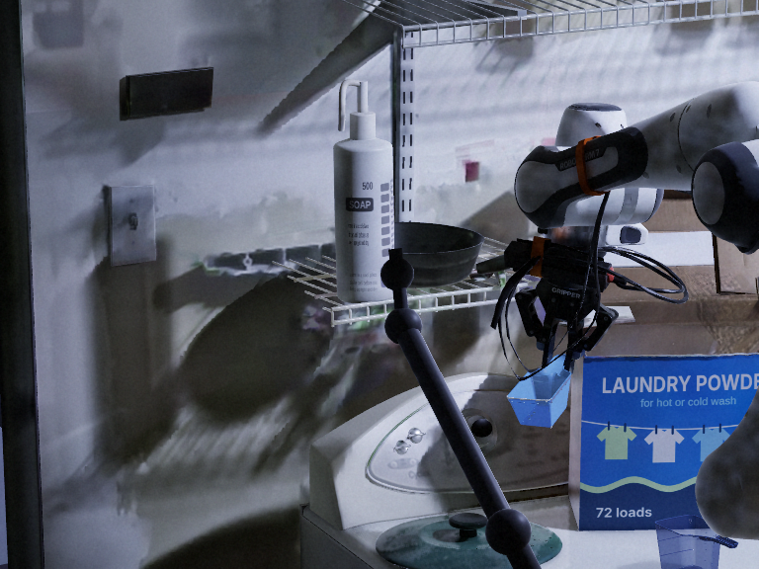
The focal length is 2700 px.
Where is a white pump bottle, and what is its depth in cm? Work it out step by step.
Location: (366, 241)
Edge pixels: (361, 81), (365, 302)
Span in the image = sqrt((365 - 361)^2 + (302 - 81)^2) = 221 px
True span: about 29.5 cm
Distance from the camera = focal length * true span / span in the image = 2700 * 29.5 / 221 = 360.4 cm
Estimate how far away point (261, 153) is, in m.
3.864
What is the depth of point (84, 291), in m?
3.779
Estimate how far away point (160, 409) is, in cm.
386.7
